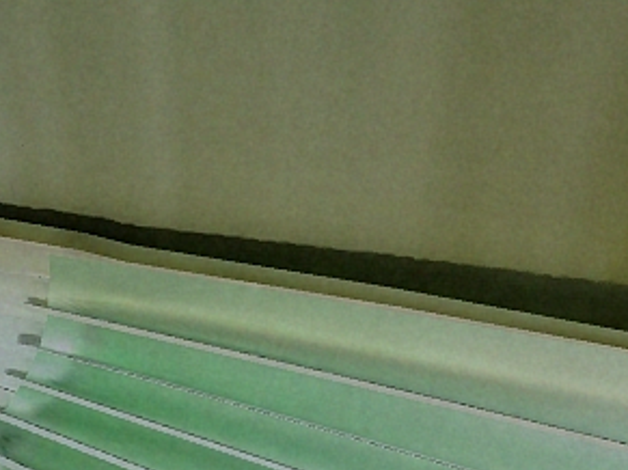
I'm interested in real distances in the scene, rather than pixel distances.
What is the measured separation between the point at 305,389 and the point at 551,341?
0.122 feet

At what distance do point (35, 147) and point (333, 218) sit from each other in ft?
0.124

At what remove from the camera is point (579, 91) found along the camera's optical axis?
0.185 m

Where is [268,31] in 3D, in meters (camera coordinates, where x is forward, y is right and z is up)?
(0.183, -0.005, 0.023)

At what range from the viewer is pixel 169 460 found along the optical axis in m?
0.239

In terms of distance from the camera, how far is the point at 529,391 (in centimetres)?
21.1

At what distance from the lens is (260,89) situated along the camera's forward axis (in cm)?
19.0

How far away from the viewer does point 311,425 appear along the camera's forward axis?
226mm

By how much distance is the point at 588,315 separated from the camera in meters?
0.213

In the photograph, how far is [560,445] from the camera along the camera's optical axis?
0.732 ft

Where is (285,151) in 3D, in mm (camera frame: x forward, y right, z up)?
(197, -3, 10)

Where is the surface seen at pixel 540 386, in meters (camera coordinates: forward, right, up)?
(0.209, 0.029, -0.020)

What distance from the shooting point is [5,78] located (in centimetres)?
19.2

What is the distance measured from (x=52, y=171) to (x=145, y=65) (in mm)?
23

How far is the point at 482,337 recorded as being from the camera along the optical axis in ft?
0.667
